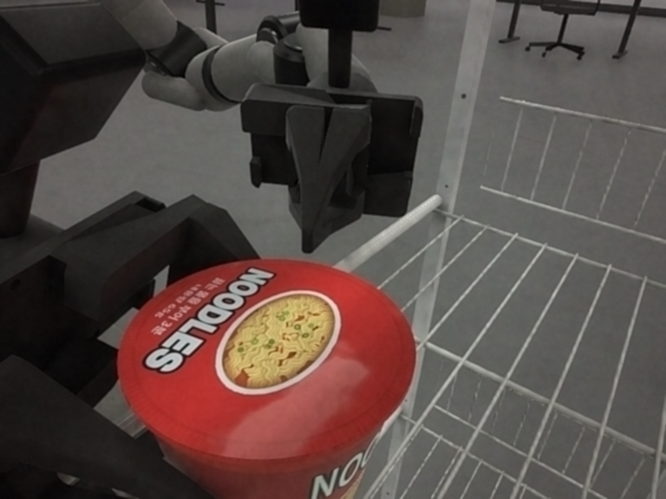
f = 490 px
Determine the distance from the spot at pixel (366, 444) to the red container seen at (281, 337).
4 centimeters
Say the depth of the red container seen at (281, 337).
16 centimeters
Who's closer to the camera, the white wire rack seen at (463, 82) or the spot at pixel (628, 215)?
the white wire rack seen at (463, 82)
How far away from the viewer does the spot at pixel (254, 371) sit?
14 centimeters
